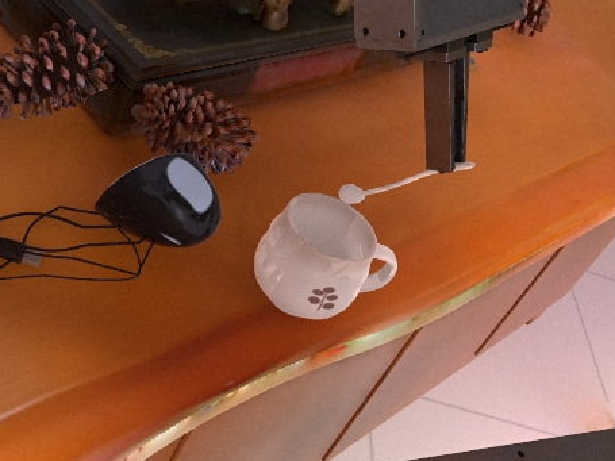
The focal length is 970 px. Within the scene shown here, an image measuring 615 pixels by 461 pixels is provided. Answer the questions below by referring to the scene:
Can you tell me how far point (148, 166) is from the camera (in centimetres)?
71.5

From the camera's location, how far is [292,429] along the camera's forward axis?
3.571ft

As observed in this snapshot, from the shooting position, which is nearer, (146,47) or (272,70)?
(146,47)

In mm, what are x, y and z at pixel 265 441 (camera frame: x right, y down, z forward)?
(-45, 227, 1038)

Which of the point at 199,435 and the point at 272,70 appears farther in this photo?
the point at 272,70

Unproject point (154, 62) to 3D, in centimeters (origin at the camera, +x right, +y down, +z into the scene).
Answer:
(-13.0, -14.3, 83.5)

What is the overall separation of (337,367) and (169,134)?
354mm

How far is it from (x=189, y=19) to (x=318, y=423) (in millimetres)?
513

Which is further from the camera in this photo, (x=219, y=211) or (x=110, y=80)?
(x=110, y=80)

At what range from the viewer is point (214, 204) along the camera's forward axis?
737 millimetres

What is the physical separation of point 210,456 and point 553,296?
3.642ft

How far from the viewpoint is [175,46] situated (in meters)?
0.868

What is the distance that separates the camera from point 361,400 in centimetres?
128.5

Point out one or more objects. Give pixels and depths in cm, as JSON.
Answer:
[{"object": "white spoon", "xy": [348, 195], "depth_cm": 74.7}, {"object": "white cup", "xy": [319, 244], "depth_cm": 81.4}, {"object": "glossy black electronics", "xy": [175, 188], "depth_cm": 71.5}, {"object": "brown pine cone", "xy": [75, 61], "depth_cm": 79.4}]

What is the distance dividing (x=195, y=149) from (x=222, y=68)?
105mm

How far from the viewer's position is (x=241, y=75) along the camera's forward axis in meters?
0.933

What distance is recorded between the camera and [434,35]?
605 mm

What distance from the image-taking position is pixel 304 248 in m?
0.723
